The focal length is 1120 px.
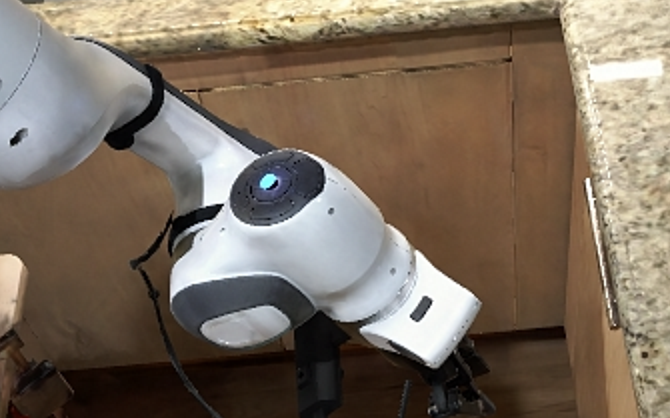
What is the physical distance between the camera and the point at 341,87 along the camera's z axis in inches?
56.86

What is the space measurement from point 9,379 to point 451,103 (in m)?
0.642

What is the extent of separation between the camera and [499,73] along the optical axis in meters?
1.425

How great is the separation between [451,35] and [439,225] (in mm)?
376

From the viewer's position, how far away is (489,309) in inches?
72.96

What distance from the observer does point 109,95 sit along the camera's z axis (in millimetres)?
754

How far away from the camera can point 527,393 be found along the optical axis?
1.950 meters

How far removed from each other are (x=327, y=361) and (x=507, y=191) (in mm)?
750

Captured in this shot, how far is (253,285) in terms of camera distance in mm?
824

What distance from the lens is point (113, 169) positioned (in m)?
1.569

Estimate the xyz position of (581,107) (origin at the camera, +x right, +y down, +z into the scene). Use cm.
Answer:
(26.8, -11.1, 121.8)

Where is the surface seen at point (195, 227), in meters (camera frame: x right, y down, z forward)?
(-0.107, 0.014, 0.869)

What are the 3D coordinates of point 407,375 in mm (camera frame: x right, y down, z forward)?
(130, 299, 2007)

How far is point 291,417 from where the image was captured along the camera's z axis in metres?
1.986

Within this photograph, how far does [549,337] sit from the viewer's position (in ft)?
6.615

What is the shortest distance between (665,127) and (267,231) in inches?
21.94
